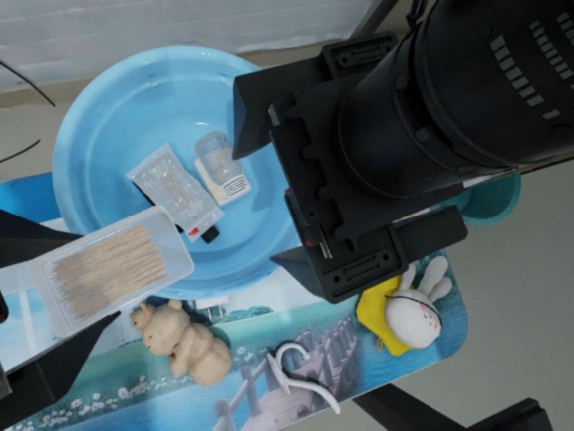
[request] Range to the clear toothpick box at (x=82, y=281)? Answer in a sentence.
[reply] The clear toothpick box at (x=82, y=281) lies at roughly 18.5 cm from the camera.
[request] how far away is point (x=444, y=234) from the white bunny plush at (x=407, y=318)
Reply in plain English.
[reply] Straight-line distance, the white bunny plush at (x=407, y=318) to point (x=444, y=234): 23.8 cm.
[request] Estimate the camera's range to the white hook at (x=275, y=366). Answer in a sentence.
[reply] The white hook at (x=275, y=366) appears at a camera distance of 35.6 cm.
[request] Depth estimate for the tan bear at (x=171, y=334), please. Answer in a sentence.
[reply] The camera is separated from the tan bear at (x=171, y=334) by 30.9 cm.
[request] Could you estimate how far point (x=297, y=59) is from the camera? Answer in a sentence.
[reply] From the viewpoint of this photo, point (x=297, y=59) is 103.8 cm away.
